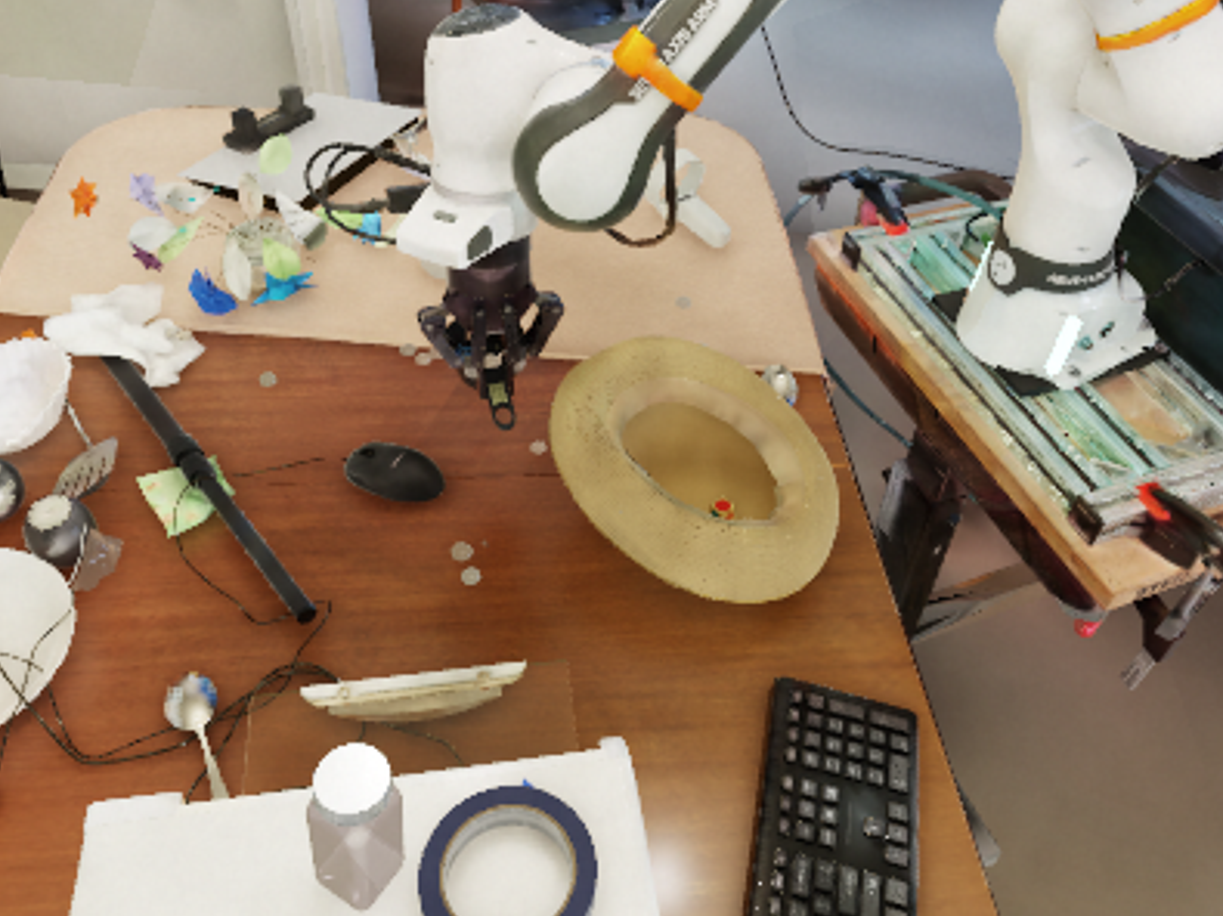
the blue tape roll at (x=537, y=806) compared to the black keyboard at (x=865, y=833), nearer - the blue tape roll
the tan hat at (x=685, y=450) real width - 31 cm
the tan hat at (x=685, y=450) depth - 121 cm
